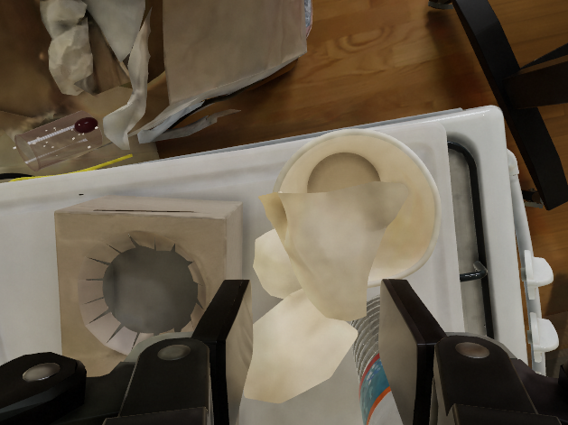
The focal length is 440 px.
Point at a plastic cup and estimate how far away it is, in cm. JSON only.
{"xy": [77, 133], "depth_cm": 50.9}
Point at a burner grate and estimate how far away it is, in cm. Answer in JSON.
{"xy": [478, 266], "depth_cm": 38.1}
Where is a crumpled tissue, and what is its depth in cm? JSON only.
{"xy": [54, 12], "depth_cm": 49.7}
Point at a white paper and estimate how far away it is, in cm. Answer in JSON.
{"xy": [123, 32], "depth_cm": 49.2}
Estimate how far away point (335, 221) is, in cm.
8.9
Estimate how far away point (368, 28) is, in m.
1.237
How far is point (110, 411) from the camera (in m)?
0.064
